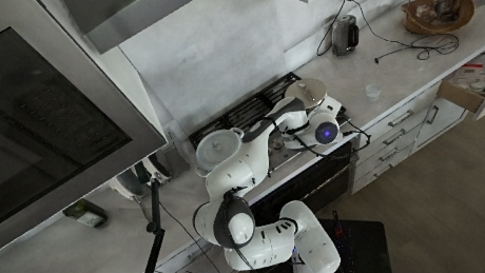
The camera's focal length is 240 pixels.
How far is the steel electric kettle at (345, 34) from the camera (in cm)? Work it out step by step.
True span ≈ 14.8 cm
Endpoints: (332, 34), (358, 34)
Span in pixels = 358 - 332 = 26 px
Depth = focal length × true span / span in pixels = 240 × 14.8 / 26 = 136.6 cm
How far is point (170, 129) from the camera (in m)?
1.397
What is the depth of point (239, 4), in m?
1.124
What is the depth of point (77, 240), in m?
1.309
